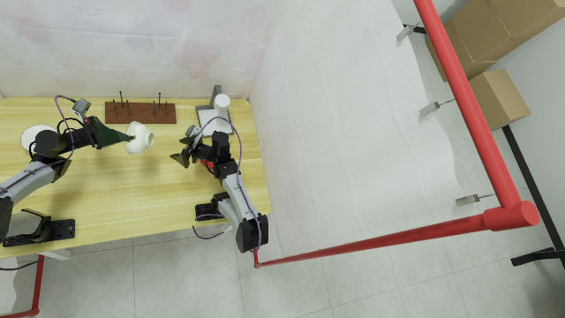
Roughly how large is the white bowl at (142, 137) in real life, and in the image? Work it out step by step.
True size ≈ 10.5 cm
Edge pixels: (139, 123), (139, 154)
Apparent size = 154 - 123 = 31 px
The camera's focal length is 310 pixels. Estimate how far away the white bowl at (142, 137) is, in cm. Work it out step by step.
Depth = focal length × true size / apparent size = 310 × 10.5 / 31 = 105.0 cm
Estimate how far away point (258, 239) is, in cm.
99.8
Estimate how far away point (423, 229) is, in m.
0.564
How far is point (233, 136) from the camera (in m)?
1.467
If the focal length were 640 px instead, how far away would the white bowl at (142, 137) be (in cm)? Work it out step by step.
Depth = focal length × true size / apparent size = 640 × 10.5 / 31 = 216.8 cm
